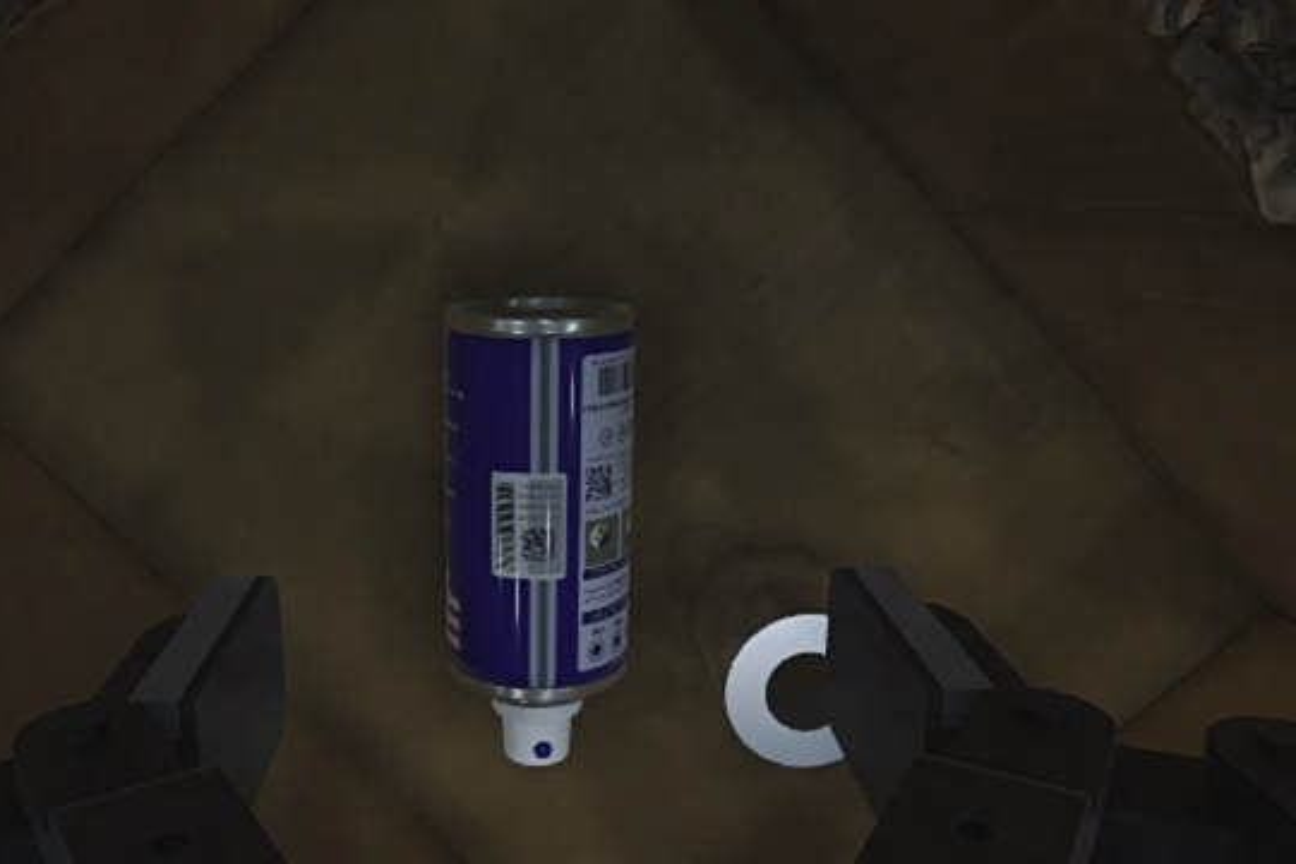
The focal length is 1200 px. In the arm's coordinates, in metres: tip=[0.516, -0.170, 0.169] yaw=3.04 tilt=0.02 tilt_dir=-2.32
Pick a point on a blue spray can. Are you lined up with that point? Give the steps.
Blue spray can: pixel (546, 639)
Spot straight below the gripper: (537, 438)
Gap right in the picture ≈ 0.002 m
Gap up in the picture ≈ -0.048 m
Picture right, in the arm's axes = (cos(yaw), sin(yaw)) = (cos(3.04), sin(3.04)) = (-0.995, 0.101)
Picture up, in the arm's axes = (-sin(yaw), cos(yaw)) = (-0.101, -0.995)
Move = gap right · picture right + gap up · picture up = 0.002 · (-0.995, 0.101) + (-0.048) · (-0.101, -0.995) = (0.003, 0.048) m
New position = tip + move = (0.516, -0.170) + (0.003, 0.048) = (0.519, -0.122) m
Length of the move = √(0.003² + 0.048²) = 0.048 m
Lined up (within 0.02 m)? 0.048 ≥ 0.02, so no
